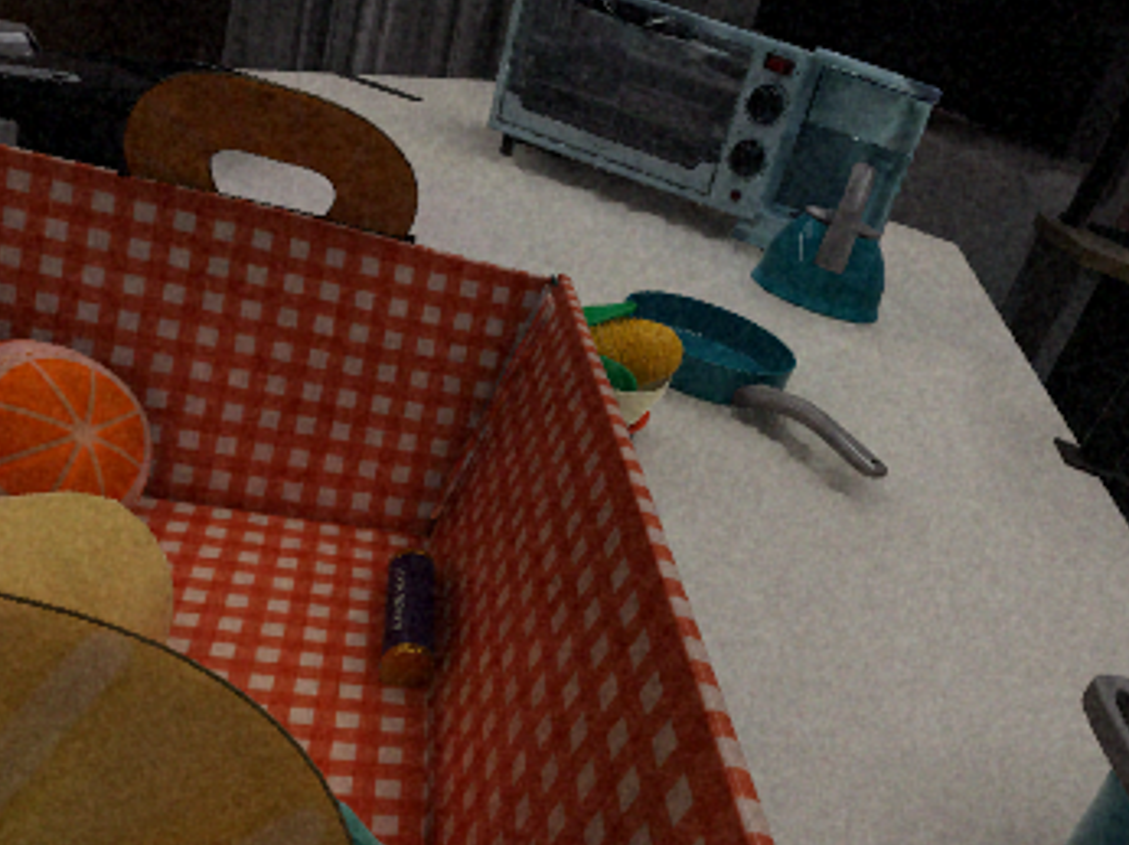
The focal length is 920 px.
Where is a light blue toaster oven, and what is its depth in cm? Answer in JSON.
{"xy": [716, 132], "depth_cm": 95.5}
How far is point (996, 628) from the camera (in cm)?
39.6
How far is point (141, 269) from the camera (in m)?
0.268
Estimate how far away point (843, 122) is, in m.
0.930
